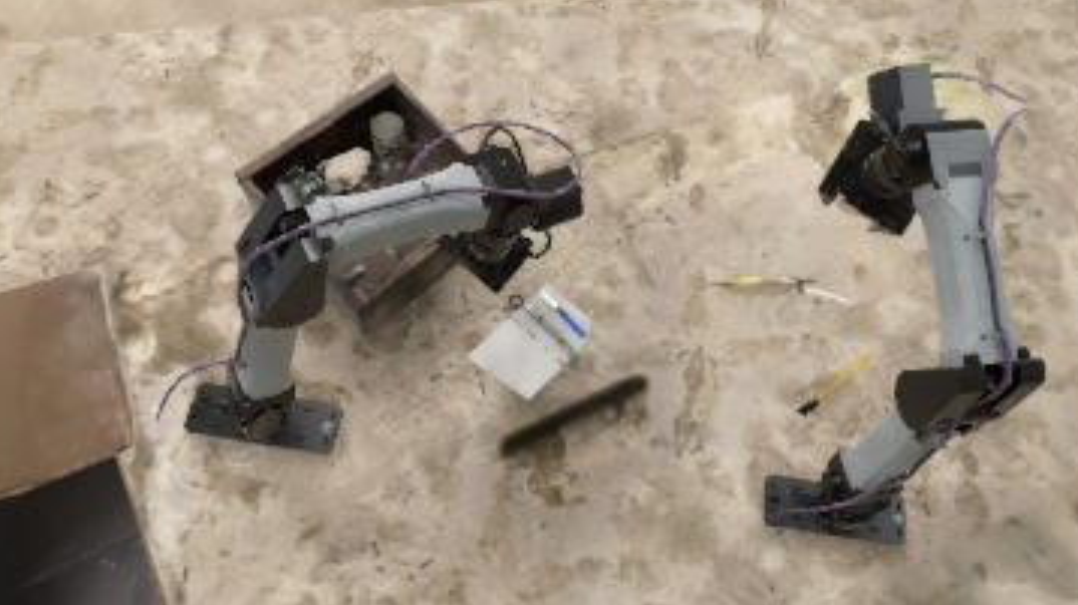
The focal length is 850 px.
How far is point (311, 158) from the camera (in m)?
1.287
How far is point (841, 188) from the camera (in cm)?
100.5
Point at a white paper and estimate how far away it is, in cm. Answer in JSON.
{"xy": [540, 362], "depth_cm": 124.2}
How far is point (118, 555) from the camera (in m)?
1.061
